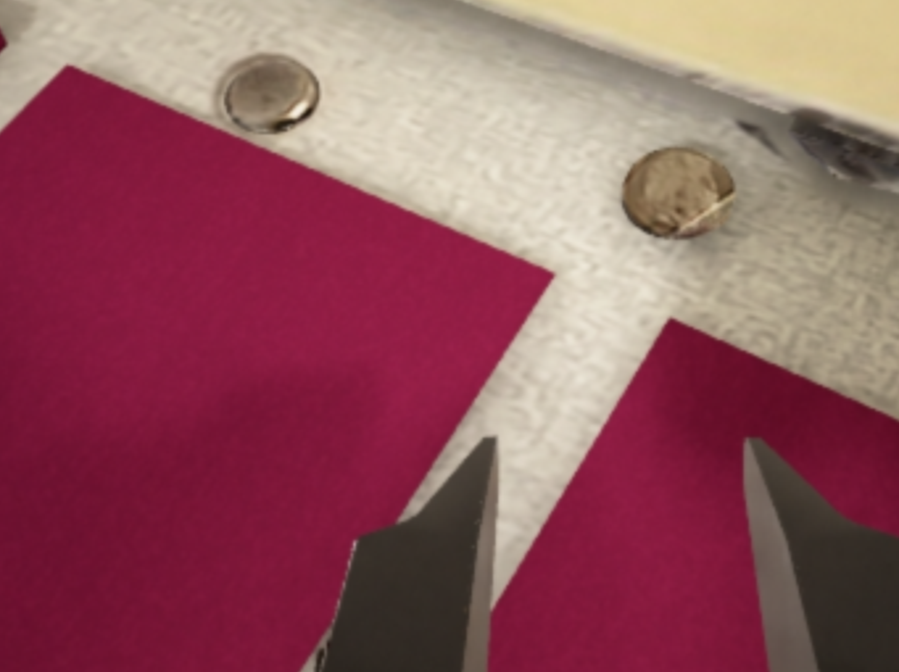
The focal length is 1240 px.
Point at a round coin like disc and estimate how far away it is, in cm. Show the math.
Position in the image: (692, 209)
Endpoints: (622, 193), (734, 193)
Size in pixels = 734 - 622 = 112 px
True size ≈ 2.2 cm
Depth = focal length · true size / size in pixels = 1240 · 2.2 / 112 = 24.4 cm
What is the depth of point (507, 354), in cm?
23.4
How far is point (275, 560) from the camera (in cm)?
21.0
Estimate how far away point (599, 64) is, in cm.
27.3
